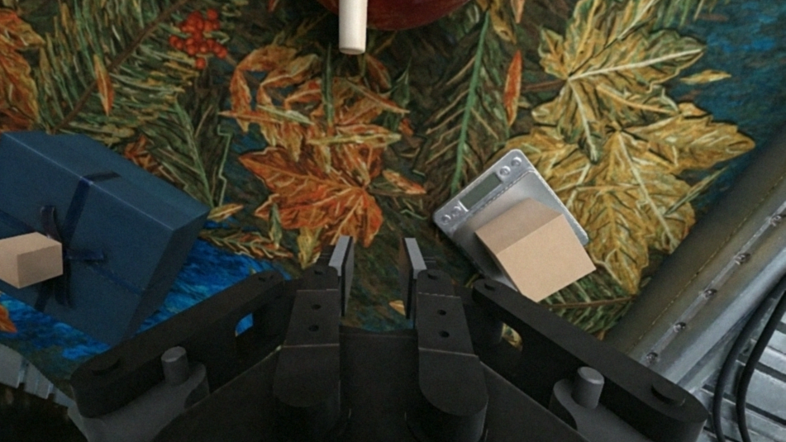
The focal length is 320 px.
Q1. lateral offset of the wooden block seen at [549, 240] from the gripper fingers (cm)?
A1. Right: 14.0 cm

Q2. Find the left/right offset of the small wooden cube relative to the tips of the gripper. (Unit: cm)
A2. Left: 27.1 cm

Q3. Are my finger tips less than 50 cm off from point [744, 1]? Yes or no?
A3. Yes

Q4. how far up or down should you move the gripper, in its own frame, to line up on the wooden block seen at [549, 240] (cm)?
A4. Down: 2.8 cm

